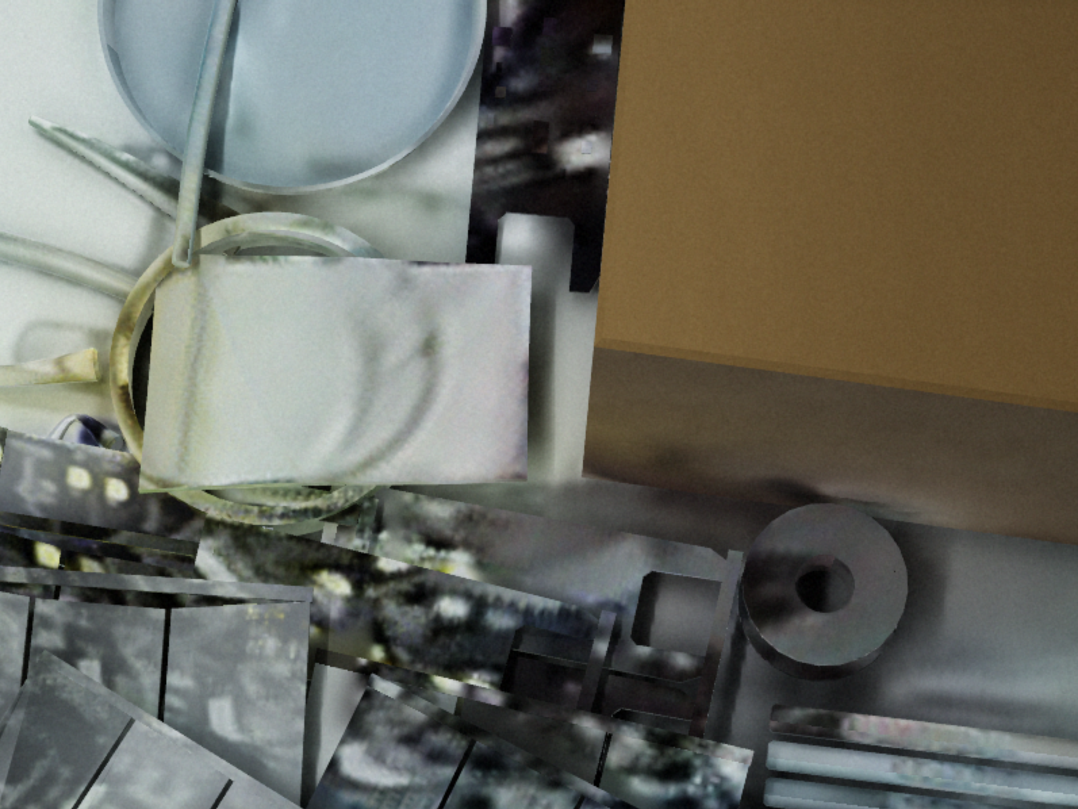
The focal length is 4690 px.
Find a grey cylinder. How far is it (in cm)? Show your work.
Position in the image: (852, 597)
Edges: (781, 672), (861, 512)
Size in the image = √((861 - 781)² + (672 - 512)²) = 179 px
Real size ≈ 4.9 cm
Distance = focal length × real size / size in the image = 4690 × 4.9 / 179 = 128.4 cm
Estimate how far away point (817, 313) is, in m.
1.143
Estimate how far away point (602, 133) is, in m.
1.297
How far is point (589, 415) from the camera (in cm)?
121.2
